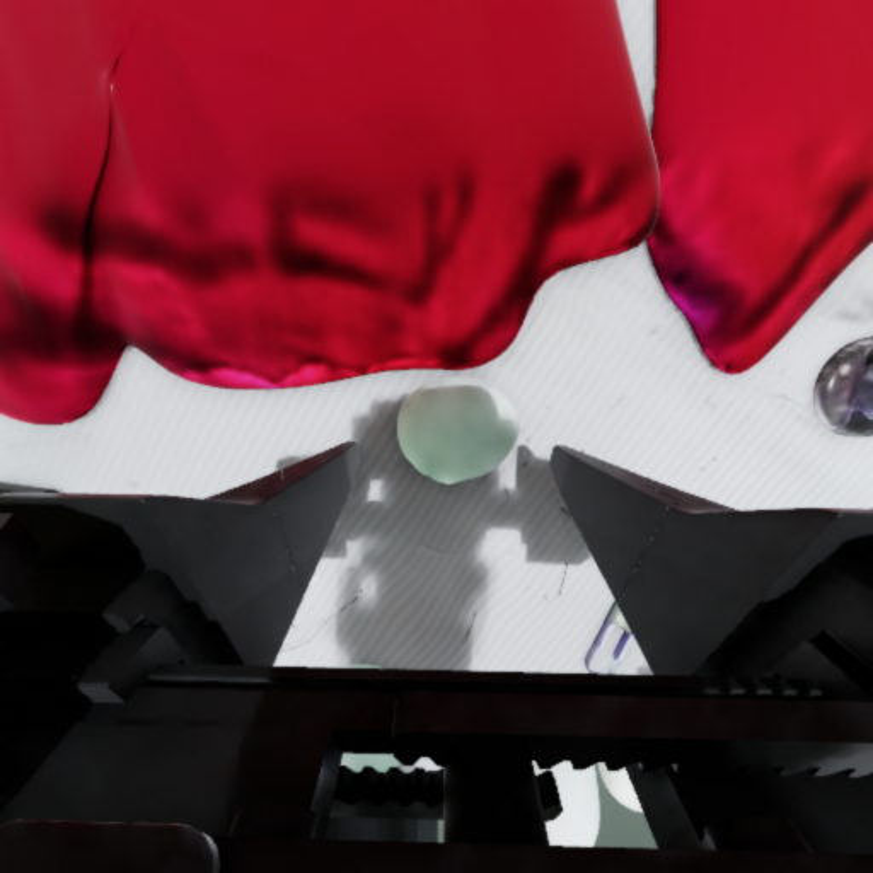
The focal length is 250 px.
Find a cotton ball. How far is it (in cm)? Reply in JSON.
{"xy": [433, 422], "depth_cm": 11.8}
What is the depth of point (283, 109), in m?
0.098
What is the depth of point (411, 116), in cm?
10.1
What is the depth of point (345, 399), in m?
0.151
